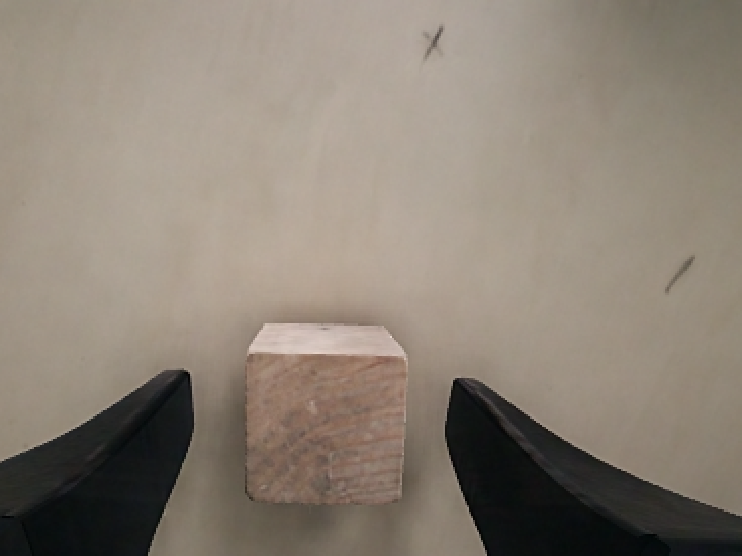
The horizontal offset in the image from the tool tip to pixel (x=205, y=100) is 34 mm to the left.
The displacement from the fingertips to pixel (x=106, y=57) in the end-effector frame is 62 mm to the left, 90 mm up and 43 mm forward.
